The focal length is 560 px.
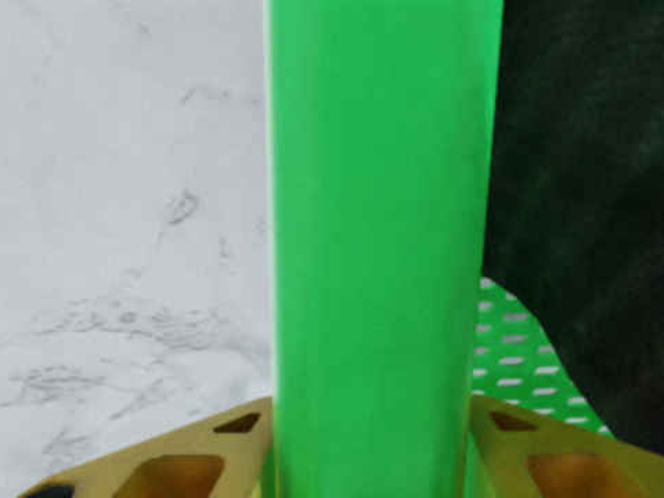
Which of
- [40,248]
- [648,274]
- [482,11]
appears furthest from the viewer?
[40,248]

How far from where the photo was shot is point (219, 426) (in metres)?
0.078

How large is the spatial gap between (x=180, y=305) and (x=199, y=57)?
0.085 meters

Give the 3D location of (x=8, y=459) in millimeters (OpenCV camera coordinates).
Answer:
(-119, 78, 215)

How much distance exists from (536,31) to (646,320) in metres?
0.052

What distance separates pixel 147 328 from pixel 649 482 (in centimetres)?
17.6

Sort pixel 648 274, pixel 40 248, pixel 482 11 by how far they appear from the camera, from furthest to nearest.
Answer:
pixel 40 248 → pixel 648 274 → pixel 482 11

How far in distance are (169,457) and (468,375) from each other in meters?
0.038

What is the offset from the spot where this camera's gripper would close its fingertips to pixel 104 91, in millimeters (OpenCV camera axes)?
(-79, -77, 88)

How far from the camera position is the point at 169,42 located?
0.586 ft

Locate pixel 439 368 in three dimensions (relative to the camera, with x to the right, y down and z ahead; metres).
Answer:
(0.012, 0.013, 0.062)

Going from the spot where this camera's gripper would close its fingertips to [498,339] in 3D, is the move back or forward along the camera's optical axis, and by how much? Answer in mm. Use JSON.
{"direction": "forward", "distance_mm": 76}

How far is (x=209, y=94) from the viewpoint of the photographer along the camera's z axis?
184 mm

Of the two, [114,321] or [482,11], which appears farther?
[114,321]

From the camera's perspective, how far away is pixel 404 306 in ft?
0.197

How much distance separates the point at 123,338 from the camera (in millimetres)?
205

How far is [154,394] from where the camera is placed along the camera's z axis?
8.36 inches

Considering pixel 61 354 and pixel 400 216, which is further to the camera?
pixel 61 354

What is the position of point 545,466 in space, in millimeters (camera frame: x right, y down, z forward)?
(26, 27, 68)

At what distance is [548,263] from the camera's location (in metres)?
0.097

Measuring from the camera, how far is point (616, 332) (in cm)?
8.2

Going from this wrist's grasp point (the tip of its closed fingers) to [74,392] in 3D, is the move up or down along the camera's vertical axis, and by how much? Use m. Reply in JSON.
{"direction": "down", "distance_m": 0.025}

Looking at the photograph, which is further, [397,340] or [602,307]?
[602,307]

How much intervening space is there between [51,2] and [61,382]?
0.127m

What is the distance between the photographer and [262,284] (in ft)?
0.667

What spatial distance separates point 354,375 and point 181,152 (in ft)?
0.473

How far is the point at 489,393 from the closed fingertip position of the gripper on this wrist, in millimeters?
93
